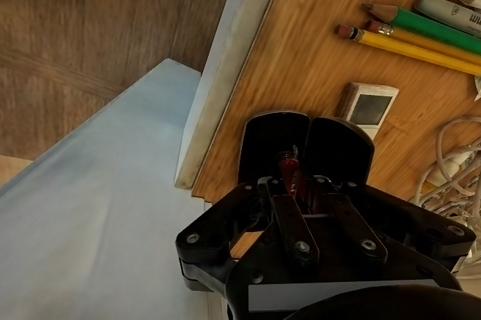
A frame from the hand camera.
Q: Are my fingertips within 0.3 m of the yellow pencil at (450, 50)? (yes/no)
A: yes
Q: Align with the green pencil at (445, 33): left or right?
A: right
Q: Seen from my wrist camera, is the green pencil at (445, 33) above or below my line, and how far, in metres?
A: 0.11 m up
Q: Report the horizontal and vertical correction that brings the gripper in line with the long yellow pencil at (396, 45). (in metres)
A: 0.08 m to the right; 0.10 m up
